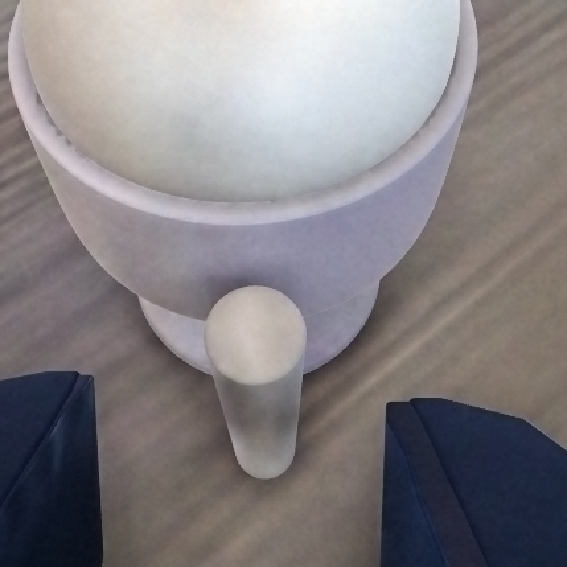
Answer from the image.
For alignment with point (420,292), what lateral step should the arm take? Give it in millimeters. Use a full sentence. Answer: The horizontal offset in the image from the tool tip to point (420,292) is 27 millimeters right.
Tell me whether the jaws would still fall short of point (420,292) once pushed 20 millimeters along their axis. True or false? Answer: true
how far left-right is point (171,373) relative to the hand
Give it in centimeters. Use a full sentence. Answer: Laterally, point (171,373) lies away from the gripper tips by 1.4 centimeters left.
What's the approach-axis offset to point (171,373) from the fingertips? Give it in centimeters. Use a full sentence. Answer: In the gripper's forward direction, the gap from the tips to point (171,373) measures 4.0 centimeters.
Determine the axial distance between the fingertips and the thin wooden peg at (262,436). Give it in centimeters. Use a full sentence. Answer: The approach-axis offset between the TCP and the thin wooden peg at (262,436) is 0.7 centimeters.
